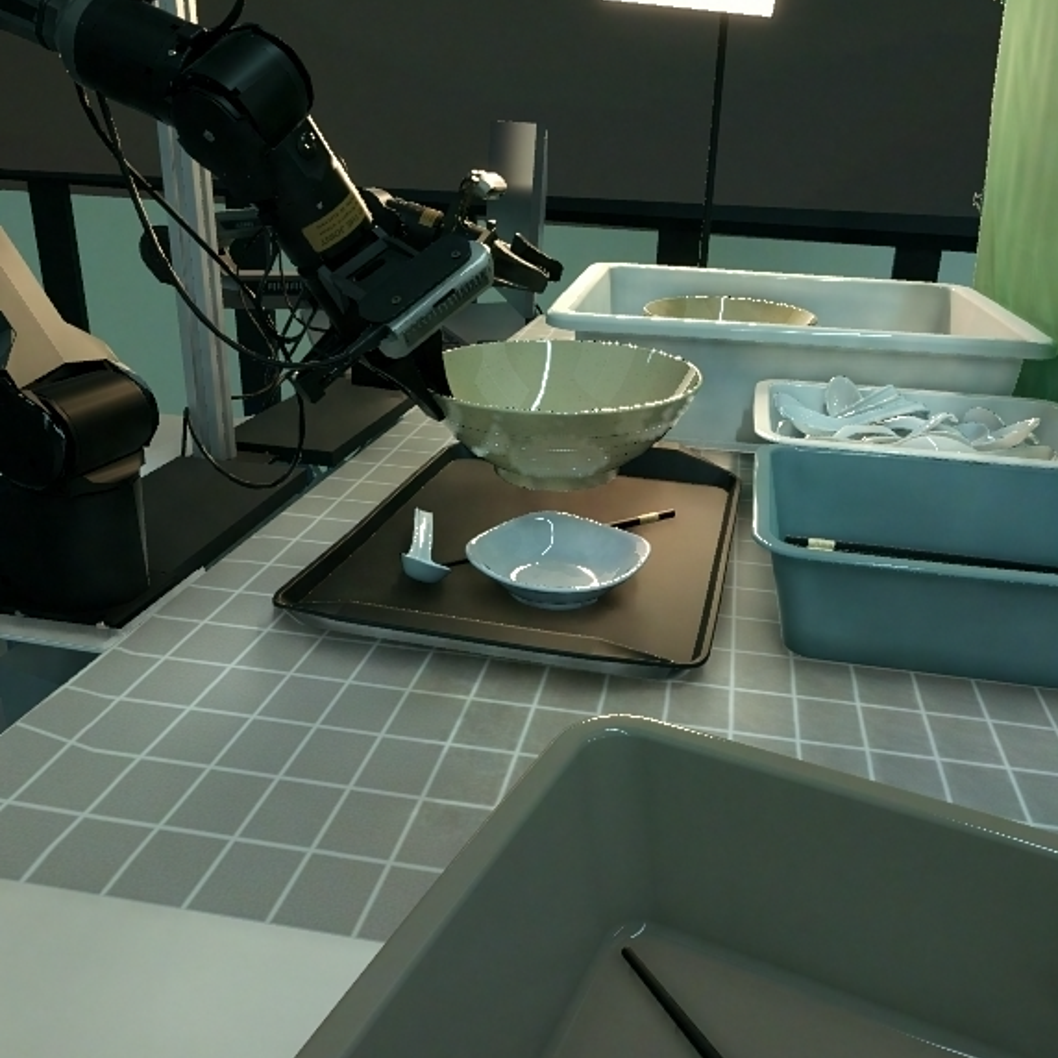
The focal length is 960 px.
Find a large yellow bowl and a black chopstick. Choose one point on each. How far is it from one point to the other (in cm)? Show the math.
Large yellow bowl: pixel (537, 444), depth ~ 65.8 cm
Black chopstick: pixel (713, 1057), depth ~ 35.8 cm
Difference across the image ~ 25.7 cm
Depth difference = 65.8 - 35.8 = 30.0 cm
Distance = sqrt(difference across the image**2 + depth difference**2) = sqrt(25.7**2 + 30.0**2) = 39.5 cm
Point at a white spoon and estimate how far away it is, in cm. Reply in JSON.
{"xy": [413, 559], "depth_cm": 67.5}
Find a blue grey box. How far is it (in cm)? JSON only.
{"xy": [1031, 627], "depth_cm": 60.2}
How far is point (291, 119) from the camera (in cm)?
53.9
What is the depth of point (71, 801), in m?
0.487
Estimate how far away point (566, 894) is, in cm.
38.2
